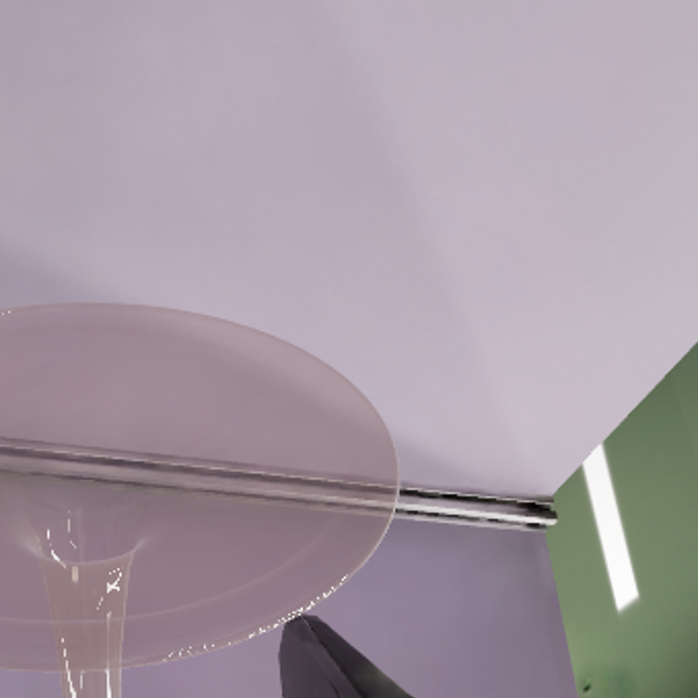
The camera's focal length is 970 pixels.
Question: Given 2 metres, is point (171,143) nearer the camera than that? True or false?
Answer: True

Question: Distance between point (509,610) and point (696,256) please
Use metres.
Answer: 0.381 metres

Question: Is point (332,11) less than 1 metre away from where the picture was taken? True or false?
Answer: True

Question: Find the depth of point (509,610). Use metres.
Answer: 0.967 metres

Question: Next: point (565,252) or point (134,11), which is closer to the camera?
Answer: Point (134,11)

